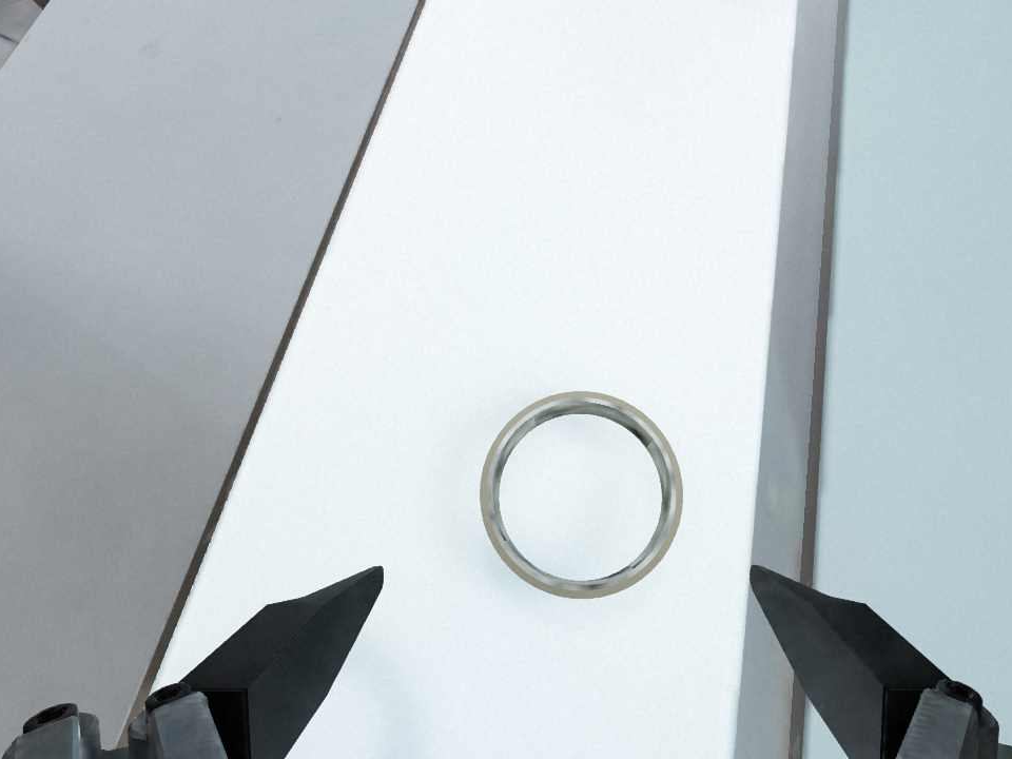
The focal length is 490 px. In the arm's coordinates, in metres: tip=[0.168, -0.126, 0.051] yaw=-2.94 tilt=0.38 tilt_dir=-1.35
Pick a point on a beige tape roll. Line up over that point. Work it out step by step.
Beige tape roll: pixel (668, 491)
Spot straight below the gripper: (568, 548)
Gap right in the picture ≈ 0.044 m
Gap up in the picture ≈ 0.024 m
Picture right, in the arm's axes = (cos(yaw), sin(yaw)) = (cos(-2.94), sin(-2.94)) = (-0.980, -0.200)
Picture up, in the arm's axes = (-sin(yaw), cos(yaw)) = (0.200, -0.980)
Move = gap right * picture right + gap up * picture up = 0.044 * (-0.980, -0.200) + 0.024 * (0.200, -0.980) = (-0.038, -0.032) m
Target = tip + move = (0.168, -0.126) + (-0.038, -0.032) = (0.130, -0.158) m
Length of the move = sqrt((-0.038)^2 + (-0.032)^2) = 0.050 m
Lined up before moving (within 0.02 m)? 0.050 >= 0.02, so no
